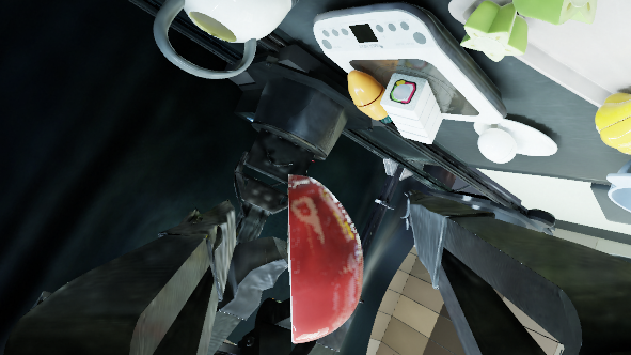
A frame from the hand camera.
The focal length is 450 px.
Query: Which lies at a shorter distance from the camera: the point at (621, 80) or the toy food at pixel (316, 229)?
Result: the toy food at pixel (316, 229)
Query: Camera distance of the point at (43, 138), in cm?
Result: 63.8 centimeters
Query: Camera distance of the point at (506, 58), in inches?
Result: 16.4 inches
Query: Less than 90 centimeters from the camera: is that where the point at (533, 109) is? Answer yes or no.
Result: yes
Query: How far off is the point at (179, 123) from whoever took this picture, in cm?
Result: 75.1 centimeters
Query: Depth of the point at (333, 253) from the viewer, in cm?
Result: 13.9 centimeters
